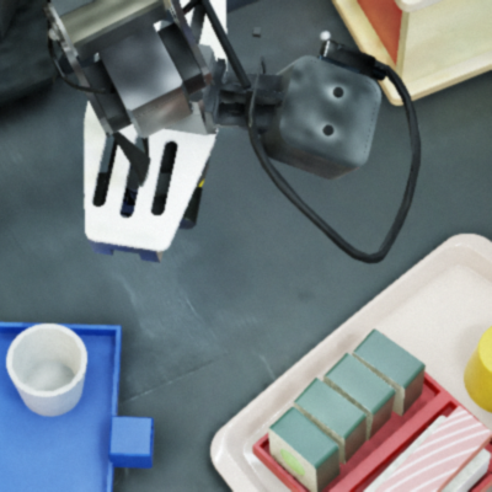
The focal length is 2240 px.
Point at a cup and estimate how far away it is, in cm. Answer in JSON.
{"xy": [57, 380], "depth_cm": 129.9}
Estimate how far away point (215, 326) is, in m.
1.32
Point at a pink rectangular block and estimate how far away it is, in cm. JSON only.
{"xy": [432, 475], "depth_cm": 122.5}
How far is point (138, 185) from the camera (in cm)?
109.9
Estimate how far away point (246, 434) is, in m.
1.28
